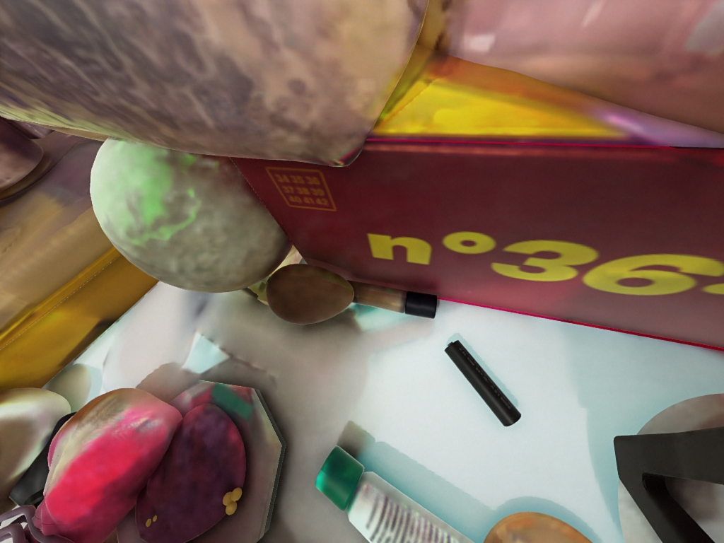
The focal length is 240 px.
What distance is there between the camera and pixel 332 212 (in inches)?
4.07

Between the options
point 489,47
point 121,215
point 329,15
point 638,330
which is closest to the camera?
point 329,15

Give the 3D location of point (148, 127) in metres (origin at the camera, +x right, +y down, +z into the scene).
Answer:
(-0.054, -0.036, 0.061)

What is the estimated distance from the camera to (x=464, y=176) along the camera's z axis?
7.1cm

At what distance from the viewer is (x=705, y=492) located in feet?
0.240

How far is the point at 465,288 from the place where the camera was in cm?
13.6

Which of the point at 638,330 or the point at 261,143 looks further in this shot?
the point at 638,330

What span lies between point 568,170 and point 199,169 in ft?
0.411

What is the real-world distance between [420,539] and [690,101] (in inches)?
6.08

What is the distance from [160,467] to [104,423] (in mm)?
36

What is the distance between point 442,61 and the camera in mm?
83

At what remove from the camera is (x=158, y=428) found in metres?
0.123

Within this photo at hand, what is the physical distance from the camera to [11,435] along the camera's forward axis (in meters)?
0.131

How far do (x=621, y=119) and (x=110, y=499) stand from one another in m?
0.230

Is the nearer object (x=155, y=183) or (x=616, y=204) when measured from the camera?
(x=616, y=204)

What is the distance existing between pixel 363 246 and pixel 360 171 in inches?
1.88

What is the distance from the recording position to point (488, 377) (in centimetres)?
12.5

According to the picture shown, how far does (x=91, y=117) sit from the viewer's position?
6.1cm

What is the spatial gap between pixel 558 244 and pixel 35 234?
28.4cm

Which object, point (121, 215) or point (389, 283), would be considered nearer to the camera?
point (121, 215)

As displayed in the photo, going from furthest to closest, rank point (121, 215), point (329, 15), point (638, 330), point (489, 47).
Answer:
1. point (638, 330)
2. point (121, 215)
3. point (489, 47)
4. point (329, 15)

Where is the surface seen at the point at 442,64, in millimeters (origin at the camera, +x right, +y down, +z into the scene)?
(27, -70, 82)

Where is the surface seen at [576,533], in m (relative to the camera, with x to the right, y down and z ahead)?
(0.085, 0.104, 0.096)
